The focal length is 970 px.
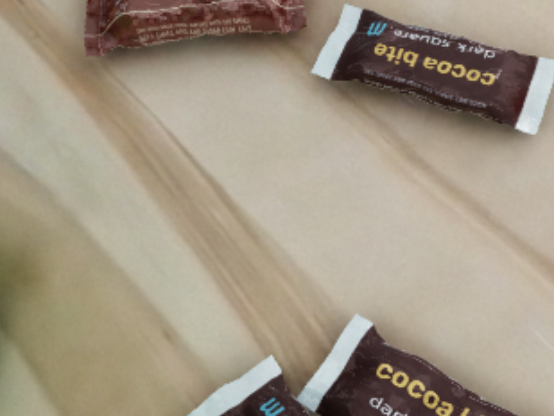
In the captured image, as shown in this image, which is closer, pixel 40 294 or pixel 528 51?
pixel 40 294

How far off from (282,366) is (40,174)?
0.117m

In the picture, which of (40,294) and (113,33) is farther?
(113,33)

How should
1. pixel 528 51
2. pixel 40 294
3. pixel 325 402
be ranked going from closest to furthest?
pixel 325 402
pixel 40 294
pixel 528 51

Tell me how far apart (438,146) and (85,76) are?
0.454 feet

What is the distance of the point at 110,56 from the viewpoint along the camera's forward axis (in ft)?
1.238

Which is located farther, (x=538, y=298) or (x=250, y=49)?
(x=250, y=49)

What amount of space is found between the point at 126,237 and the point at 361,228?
0.081 meters

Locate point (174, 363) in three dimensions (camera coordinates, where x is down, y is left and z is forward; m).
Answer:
(0.050, 0.033, 0.311)

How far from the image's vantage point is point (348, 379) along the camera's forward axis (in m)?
0.292

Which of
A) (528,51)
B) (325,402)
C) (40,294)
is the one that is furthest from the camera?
(528,51)

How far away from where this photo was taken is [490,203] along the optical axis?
326 mm

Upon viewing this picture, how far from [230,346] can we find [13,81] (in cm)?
14.3

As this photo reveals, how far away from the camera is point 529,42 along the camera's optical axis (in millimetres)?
358

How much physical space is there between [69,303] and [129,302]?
0.021 m

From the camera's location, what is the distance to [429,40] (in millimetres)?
347

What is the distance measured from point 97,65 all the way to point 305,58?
0.266ft

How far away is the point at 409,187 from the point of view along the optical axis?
0.333m

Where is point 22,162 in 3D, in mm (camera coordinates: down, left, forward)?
(-17, 93, 357)

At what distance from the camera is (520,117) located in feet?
1.097

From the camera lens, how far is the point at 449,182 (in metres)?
0.332

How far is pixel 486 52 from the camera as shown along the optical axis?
341 mm

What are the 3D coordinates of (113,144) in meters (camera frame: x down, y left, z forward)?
(-0.023, 0.060, 0.356)
